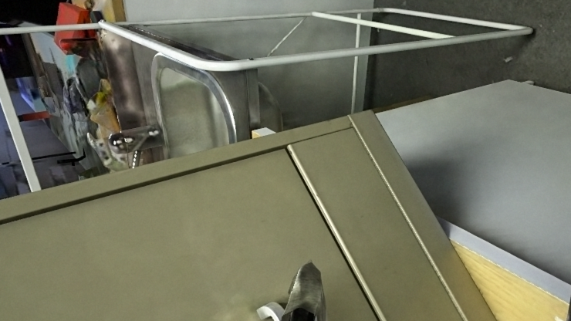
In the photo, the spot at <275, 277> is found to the left of the gripper.
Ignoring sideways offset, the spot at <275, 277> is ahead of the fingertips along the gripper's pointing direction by 7in.
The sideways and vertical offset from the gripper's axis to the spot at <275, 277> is 4in to the left and 3in down.
